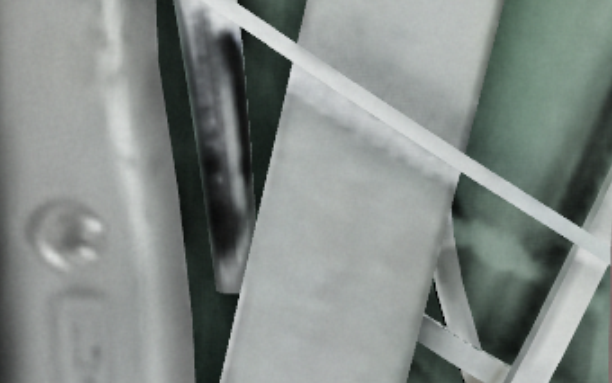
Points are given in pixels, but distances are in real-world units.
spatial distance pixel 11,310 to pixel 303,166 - 5.5 centimetres
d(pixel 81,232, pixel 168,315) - 2.1 centimetres
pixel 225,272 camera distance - 22.9 centimetres
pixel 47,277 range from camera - 21.7 centimetres
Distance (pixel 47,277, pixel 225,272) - 3.2 centimetres
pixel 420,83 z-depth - 22.0 centimetres
